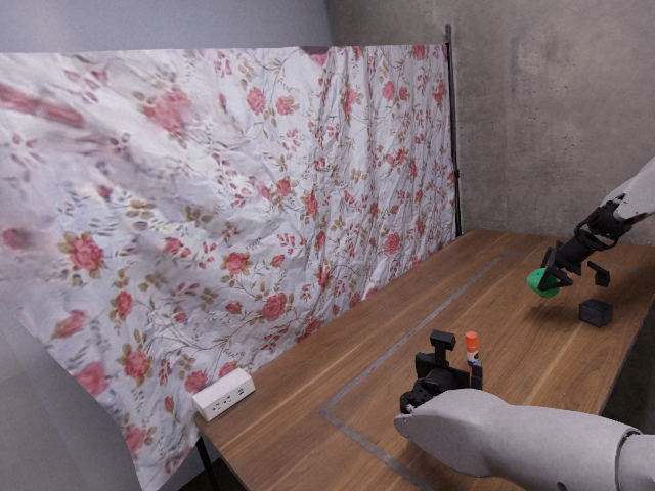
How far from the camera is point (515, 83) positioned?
1.466 meters

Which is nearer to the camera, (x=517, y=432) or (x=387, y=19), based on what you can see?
(x=517, y=432)

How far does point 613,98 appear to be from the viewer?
1259mm

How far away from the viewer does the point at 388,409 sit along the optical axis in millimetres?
835

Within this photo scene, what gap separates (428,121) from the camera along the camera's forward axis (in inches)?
58.87

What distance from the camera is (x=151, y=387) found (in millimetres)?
802

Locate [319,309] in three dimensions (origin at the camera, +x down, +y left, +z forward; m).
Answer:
(0.206, 0.025, 1.175)

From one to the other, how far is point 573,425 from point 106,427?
5.579 ft

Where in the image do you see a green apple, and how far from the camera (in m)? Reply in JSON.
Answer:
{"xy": [531, 282], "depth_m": 0.959}

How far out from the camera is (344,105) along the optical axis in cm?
115.0

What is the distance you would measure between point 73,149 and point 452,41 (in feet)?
5.055

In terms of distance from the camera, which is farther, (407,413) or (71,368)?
(71,368)

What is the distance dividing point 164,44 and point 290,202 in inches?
41.10

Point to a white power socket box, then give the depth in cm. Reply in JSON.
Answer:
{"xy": [227, 393], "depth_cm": 92.2}

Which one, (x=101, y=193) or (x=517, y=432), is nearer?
(x=517, y=432)

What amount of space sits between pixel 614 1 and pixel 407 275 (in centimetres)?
112.3

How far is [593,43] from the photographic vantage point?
1248 millimetres

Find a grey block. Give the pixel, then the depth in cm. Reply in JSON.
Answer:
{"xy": [596, 312], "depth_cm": 95.5}

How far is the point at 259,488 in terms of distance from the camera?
710 mm

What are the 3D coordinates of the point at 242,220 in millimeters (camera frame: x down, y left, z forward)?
(-62, 213, 910)
